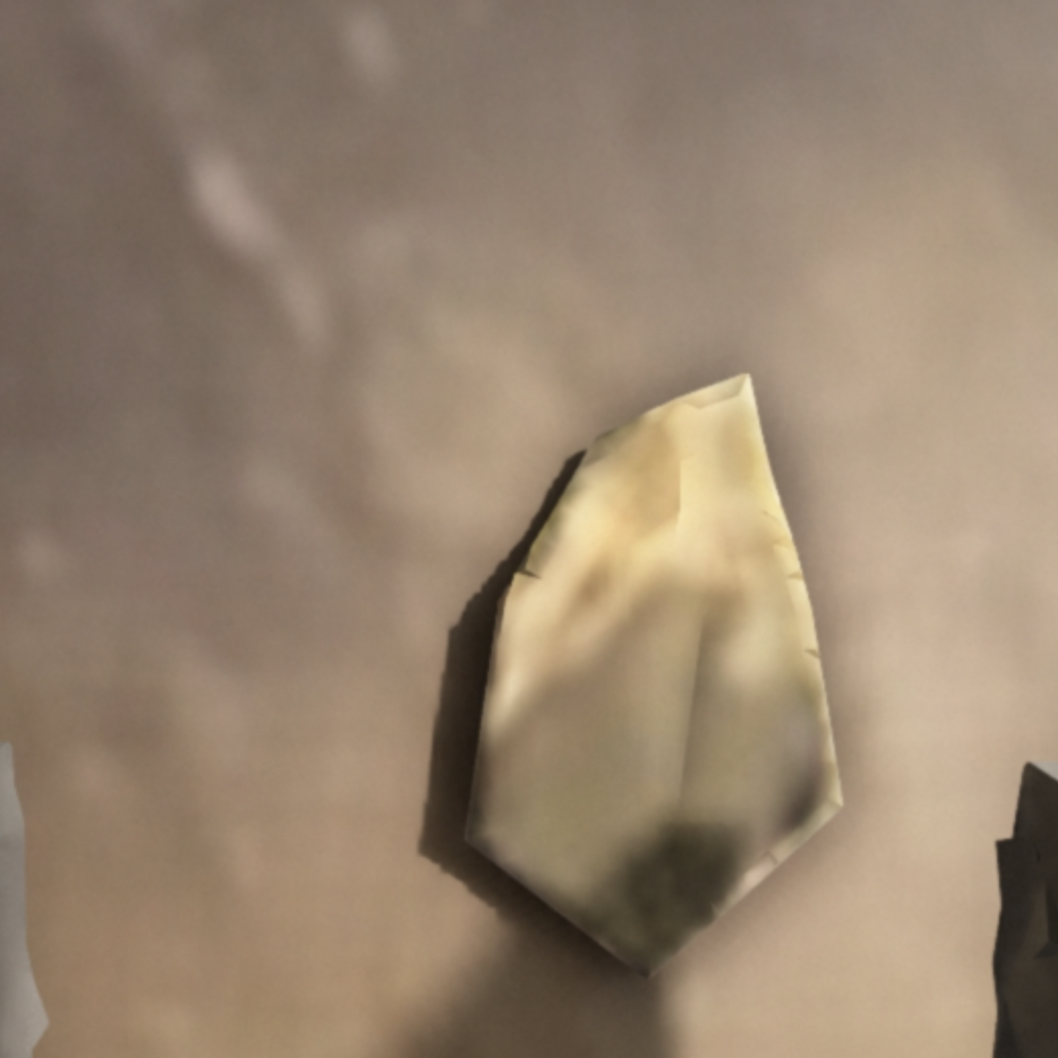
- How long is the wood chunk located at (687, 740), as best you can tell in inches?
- 1.1 in
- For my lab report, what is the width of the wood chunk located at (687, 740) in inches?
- 0.8 in
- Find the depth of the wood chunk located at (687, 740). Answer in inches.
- 4.1 in
